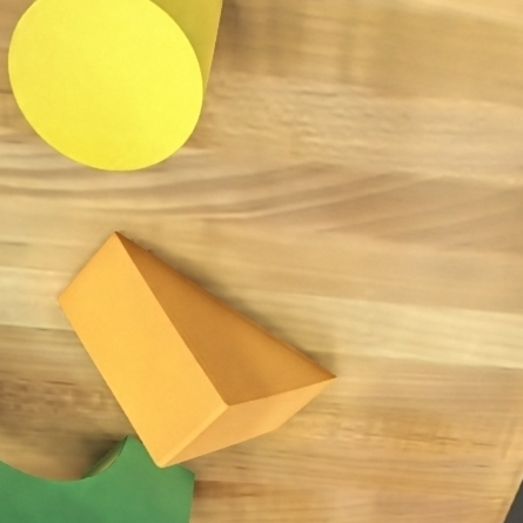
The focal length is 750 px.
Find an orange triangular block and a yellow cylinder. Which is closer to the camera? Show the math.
Orange triangular block: at (182, 340), depth: about 24.2 cm
Yellow cylinder: at (81, 68), depth: about 14.7 cm
Compare the depths: 14.7 < 24.2
Closer to the camera: yellow cylinder
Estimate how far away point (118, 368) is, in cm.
25.6
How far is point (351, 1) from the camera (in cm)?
21.4
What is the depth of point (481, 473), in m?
0.338
